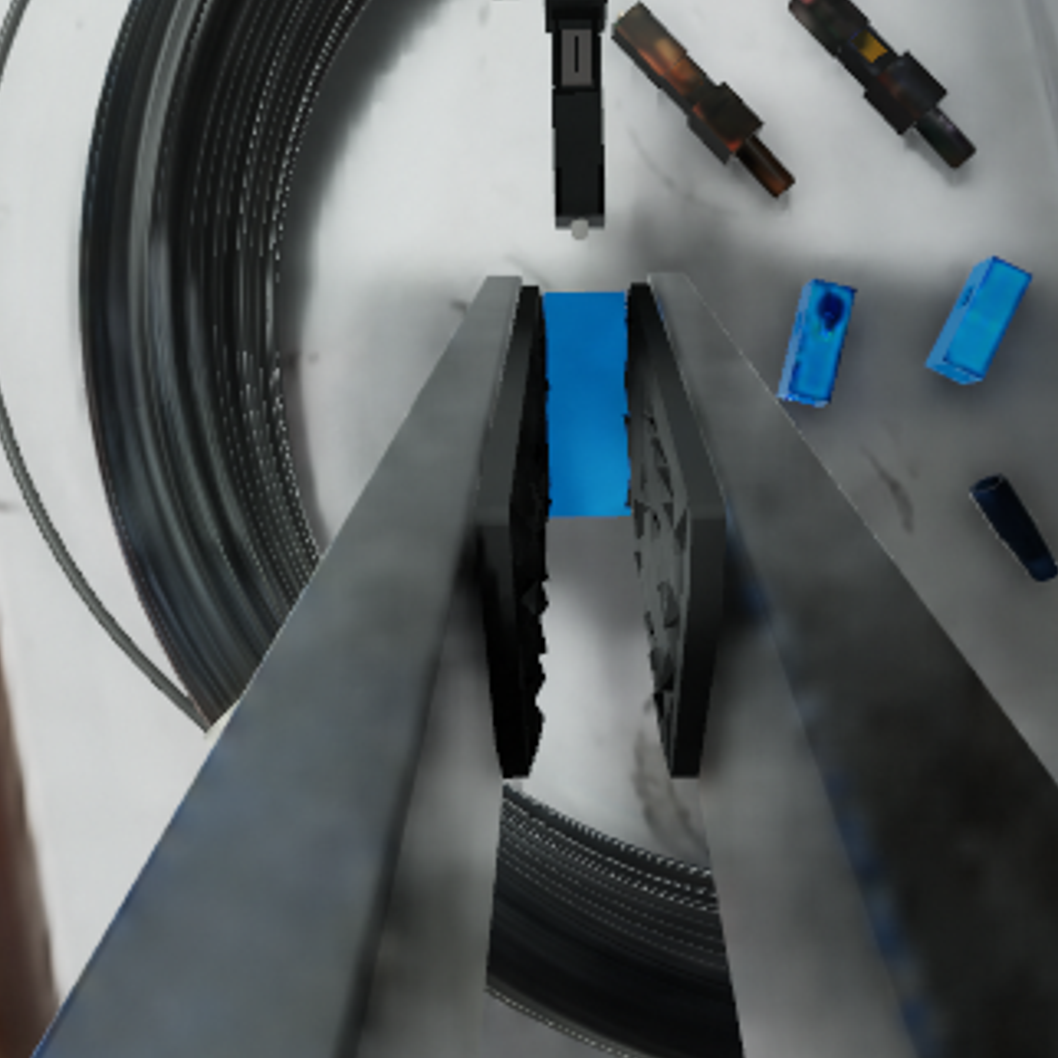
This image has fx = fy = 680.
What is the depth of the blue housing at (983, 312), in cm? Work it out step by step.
Physical span: about 2.7 cm
Opposite edges: (951, 377), (1008, 263)
Span in pixels = sqrt((1008 - 951)^2 + (377 - 263)^2) = 127 px
Depth = focal length * physical span / span in pixels = 680 * 2.7 / 127 = 14.5 cm
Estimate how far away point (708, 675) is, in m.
0.04
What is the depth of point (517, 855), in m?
0.12
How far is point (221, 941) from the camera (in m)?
0.02
